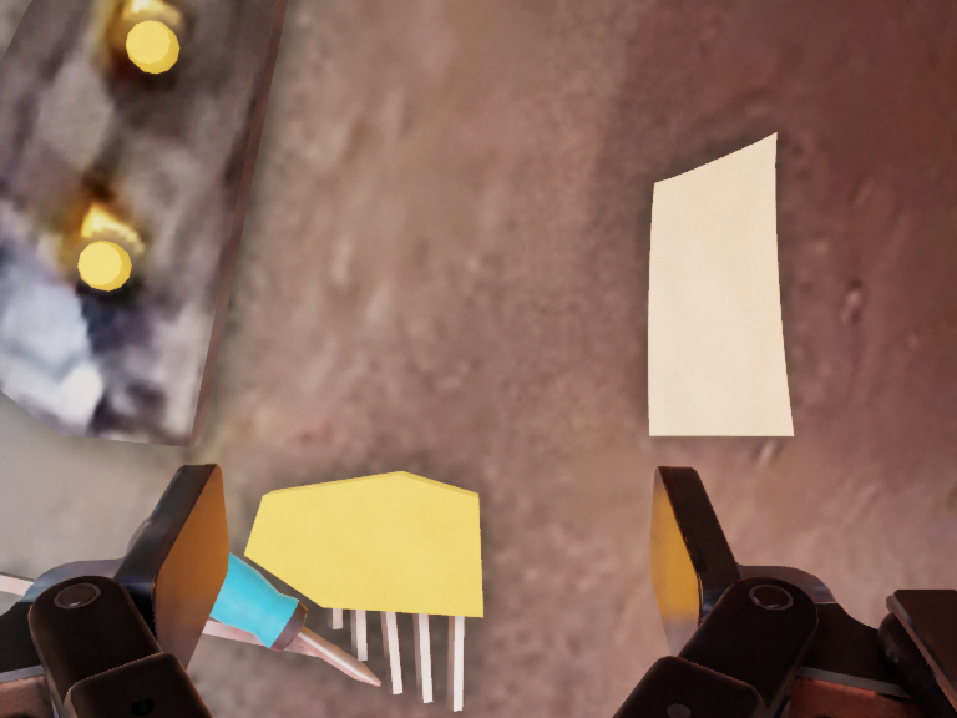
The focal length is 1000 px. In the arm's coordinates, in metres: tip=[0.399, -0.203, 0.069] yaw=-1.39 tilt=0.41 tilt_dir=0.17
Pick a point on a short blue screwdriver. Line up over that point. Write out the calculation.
Short blue screwdriver: at (276, 631)
Spot straight below the gripper: (454, 448)
Offset right in the image ≈ -0.055 m
Offset up in the image ≈ -0.057 m
Image right, in the arm's axes = (cos(yaw), sin(yaw)) = (cos(-1.39), sin(-1.39)) = (0.180, -0.984)
Image up, in the arm's axes = (-sin(yaw), cos(yaw)) = (0.984, 0.180)
Move = offset right · image right + offset up · image up = -0.055 · (0.180, -0.984) + (-0.057) · (0.984, 0.180) = (-0.066, 0.044) m
Target = tip + move = (0.399, -0.203) + (-0.066, 0.044) = (0.333, -0.159) m
Length of the move = √((-0.066)² + 0.044²) = 0.079 m
Lined up already (within 0.02 m)? 0.079 ≥ 0.02, so no
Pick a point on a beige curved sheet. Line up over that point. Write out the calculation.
Beige curved sheet: at (723, 205)
Spot straight below the gripper: (454, 448)
Offset right in the image ≈ 0.087 m
Offset up in the image ≈ 0.079 m
Image right, in the arm's axes = (cos(yaw), sin(yaw)) = (cos(-1.39), sin(-1.39)) = (0.180, -0.984)
Image up, in the arm's axes = (-sin(yaw), cos(yaw)) = (0.984, 0.180)
Move = offset right · image right + offset up · image up = 0.087 · (0.180, -0.984) + 0.079 · (0.984, 0.180) = (0.093, -0.071) m
Target = tip + move = (0.399, -0.203) + (0.093, -0.071) = (0.492, -0.274) m
Length of the move = √(0.093² + (-0.071)²) = 0.117 m
Lined up already (within 0.02 m)? 0.117 ≥ 0.02, so no
